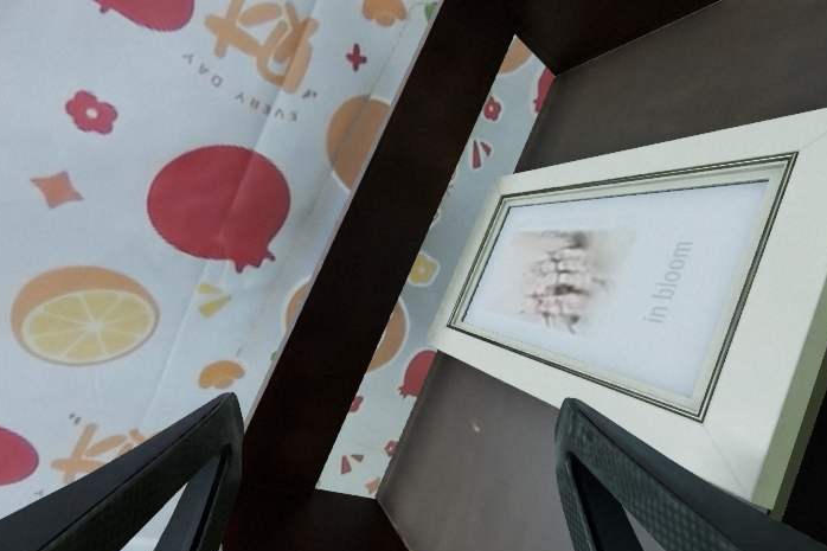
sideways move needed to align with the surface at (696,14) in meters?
right 0.180
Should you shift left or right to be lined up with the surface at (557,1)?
right
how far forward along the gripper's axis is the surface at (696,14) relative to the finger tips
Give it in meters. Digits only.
0.209
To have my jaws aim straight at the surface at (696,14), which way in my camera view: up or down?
up
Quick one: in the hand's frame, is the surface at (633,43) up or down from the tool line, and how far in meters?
up 0.105
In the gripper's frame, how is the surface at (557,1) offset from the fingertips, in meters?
right 0.109, up 0.130, forward 0.249
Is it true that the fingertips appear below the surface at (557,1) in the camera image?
yep
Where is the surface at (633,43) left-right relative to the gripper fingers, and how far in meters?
right 0.163
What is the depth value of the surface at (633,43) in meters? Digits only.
0.259
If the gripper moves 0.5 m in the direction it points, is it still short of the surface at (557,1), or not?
nope
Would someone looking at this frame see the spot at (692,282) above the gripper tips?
yep
